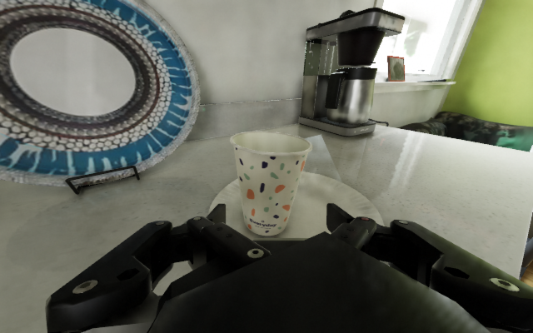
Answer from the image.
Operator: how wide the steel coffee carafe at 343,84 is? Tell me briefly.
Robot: My estimate is 16.0 cm.
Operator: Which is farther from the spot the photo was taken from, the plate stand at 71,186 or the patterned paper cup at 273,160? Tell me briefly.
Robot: The plate stand, it's more distant.
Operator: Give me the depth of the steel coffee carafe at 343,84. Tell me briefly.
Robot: Close to 58.9 cm.
